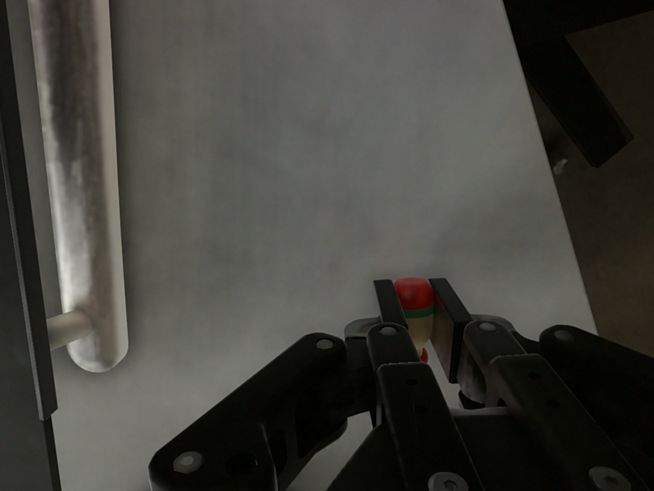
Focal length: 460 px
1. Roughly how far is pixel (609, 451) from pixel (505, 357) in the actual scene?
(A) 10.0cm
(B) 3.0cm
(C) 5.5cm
(B)
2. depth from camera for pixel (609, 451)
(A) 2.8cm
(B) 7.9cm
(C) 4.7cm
(B)
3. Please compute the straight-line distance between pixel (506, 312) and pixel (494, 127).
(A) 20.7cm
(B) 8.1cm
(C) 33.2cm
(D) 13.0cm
(B)
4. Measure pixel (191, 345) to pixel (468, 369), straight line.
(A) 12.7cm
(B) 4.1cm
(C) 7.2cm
(A)
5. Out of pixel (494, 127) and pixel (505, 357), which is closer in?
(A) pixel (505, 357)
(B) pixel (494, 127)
(A)
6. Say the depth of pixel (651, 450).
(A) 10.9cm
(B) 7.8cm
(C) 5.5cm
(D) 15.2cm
(A)
